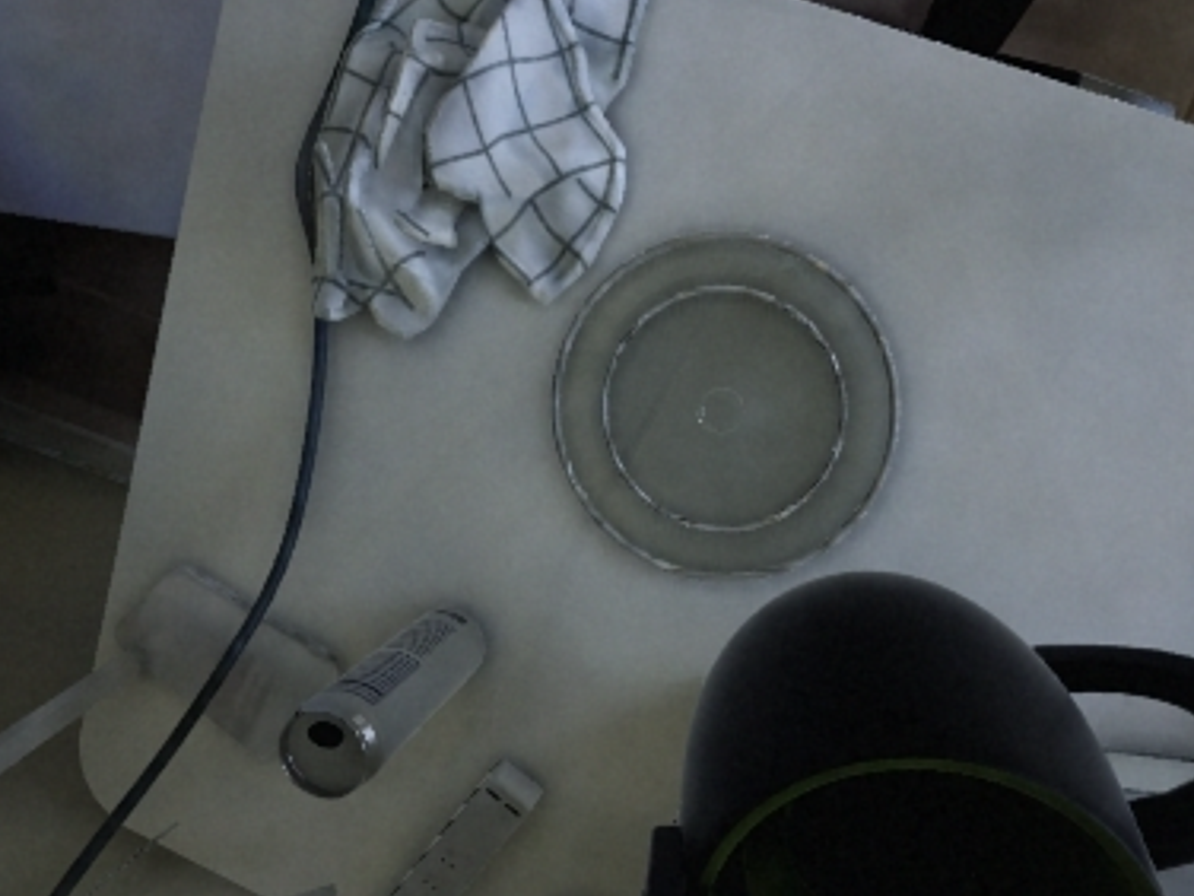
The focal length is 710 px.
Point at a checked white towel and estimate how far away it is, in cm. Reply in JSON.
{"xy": [481, 90], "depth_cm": 42.4}
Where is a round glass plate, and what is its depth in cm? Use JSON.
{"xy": [668, 440], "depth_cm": 49.0}
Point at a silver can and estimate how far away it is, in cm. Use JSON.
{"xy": [382, 706], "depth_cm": 41.6}
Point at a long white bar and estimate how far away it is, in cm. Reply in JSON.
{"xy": [496, 795], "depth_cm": 53.4}
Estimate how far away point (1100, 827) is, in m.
0.122
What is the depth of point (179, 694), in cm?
58.5
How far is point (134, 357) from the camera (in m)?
1.395
